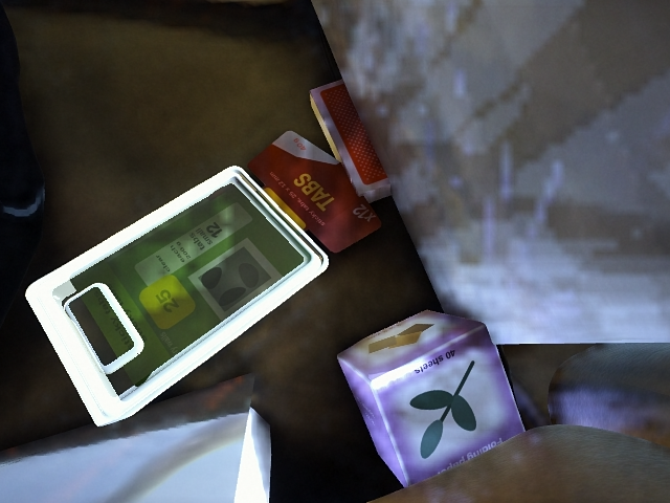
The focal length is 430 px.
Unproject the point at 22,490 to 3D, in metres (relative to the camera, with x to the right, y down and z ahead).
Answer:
(-0.100, 0.076, 0.138)

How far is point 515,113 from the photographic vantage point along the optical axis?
0.11m

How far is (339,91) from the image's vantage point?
11.96 inches

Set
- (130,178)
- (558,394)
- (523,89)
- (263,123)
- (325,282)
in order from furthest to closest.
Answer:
(263,123)
(130,178)
(325,282)
(558,394)
(523,89)

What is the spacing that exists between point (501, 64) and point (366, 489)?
0.21m

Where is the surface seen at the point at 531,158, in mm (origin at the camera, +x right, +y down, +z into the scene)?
(51, -24, 112)

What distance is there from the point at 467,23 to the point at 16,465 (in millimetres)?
227

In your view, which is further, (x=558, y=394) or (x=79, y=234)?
(x=79, y=234)

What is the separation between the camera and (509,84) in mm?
109

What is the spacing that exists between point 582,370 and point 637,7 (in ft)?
0.57

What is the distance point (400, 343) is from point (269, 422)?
7.9 cm

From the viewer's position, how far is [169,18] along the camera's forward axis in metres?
0.32

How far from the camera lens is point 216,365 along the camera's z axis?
0.23 metres

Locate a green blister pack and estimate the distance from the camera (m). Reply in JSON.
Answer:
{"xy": [142, 333], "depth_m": 0.224}

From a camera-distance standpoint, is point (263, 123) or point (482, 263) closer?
point (482, 263)

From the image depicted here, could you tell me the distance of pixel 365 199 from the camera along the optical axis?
274mm

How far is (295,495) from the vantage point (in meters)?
0.22

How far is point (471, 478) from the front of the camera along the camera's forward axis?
142 millimetres
